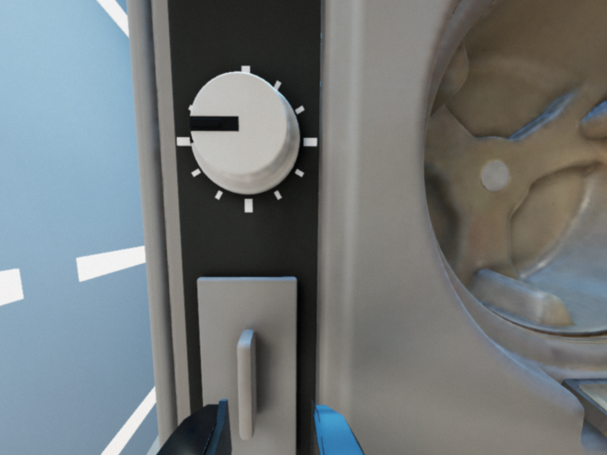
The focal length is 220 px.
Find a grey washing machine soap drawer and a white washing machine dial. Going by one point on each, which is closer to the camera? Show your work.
Grey washing machine soap drawer: pixel (263, 399), depth: about 11.3 cm
White washing machine dial: pixel (230, 137), depth: about 8.5 cm
Depths: 8.5 < 11.3
Closer to the camera: white washing machine dial
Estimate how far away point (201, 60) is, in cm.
9.9
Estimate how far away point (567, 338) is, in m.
0.142
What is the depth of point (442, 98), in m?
0.150
